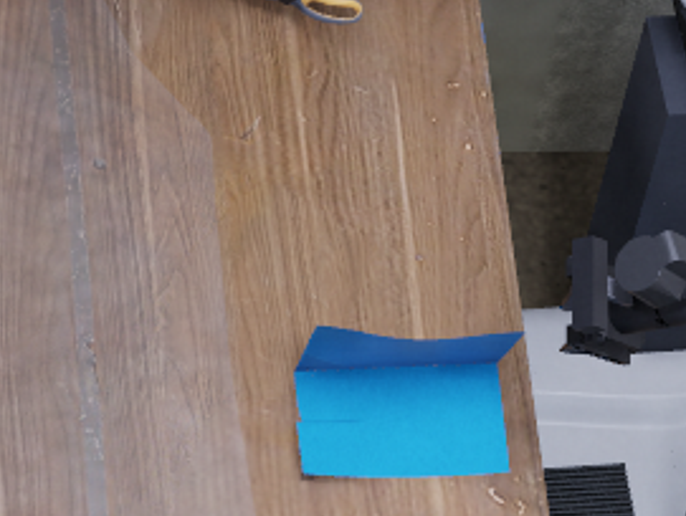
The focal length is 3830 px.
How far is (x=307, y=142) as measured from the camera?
4.179 metres

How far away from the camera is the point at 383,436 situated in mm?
3969

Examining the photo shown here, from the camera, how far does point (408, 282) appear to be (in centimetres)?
408.7

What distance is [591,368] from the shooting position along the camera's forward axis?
4643 mm

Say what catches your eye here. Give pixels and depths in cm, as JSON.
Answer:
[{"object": "blue folded card", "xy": [398, 431], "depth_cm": 397.5}]

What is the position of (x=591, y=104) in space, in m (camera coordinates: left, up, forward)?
(-0.338, 0.208, 5.206)

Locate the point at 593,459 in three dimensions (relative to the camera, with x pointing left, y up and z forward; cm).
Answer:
(-30.1, -24.2, 460.4)

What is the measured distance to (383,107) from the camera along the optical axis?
4.218 meters

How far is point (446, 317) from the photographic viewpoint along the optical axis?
4066 millimetres

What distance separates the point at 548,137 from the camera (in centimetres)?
526.0

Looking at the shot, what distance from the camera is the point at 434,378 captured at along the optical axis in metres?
4.018
